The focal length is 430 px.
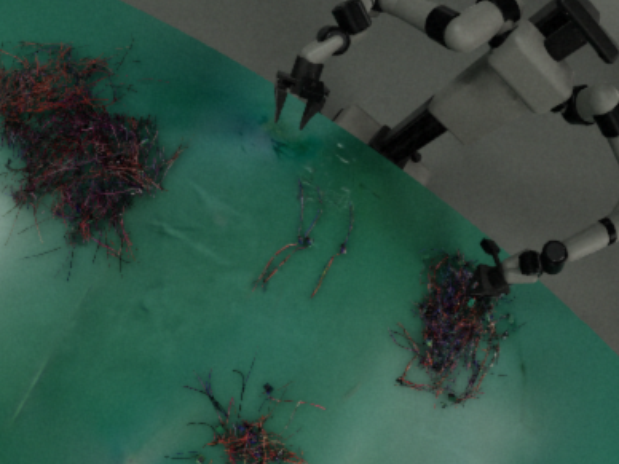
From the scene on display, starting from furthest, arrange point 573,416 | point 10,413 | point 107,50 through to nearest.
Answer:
point 573,416 → point 107,50 → point 10,413

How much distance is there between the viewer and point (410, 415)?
99.6cm

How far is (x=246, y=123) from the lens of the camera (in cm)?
100.3

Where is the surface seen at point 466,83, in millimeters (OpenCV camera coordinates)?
(406, -375, 1007)

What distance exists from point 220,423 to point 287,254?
1.319 ft

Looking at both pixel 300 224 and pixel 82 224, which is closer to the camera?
pixel 82 224

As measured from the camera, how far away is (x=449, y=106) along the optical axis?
1099mm

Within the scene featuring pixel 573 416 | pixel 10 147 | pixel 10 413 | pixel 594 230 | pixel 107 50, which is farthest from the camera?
pixel 573 416

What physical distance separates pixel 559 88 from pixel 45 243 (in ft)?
3.821

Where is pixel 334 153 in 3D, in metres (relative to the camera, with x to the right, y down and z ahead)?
(0.064, -0.196, 1.071)

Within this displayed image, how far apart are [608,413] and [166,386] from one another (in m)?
1.618

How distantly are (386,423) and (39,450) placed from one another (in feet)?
2.620

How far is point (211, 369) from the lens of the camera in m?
0.850

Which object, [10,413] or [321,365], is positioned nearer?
[10,413]

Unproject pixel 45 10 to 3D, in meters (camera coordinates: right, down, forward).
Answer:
(-0.672, -0.601, 0.877)

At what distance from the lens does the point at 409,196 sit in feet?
3.698

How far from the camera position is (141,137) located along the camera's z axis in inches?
35.23

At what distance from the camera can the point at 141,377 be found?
0.794m

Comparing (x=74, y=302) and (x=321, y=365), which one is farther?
(x=321, y=365)

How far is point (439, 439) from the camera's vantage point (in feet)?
3.321

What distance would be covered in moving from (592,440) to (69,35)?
7.017 ft

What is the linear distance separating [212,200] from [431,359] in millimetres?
649

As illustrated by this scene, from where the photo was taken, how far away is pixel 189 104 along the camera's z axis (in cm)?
96.2
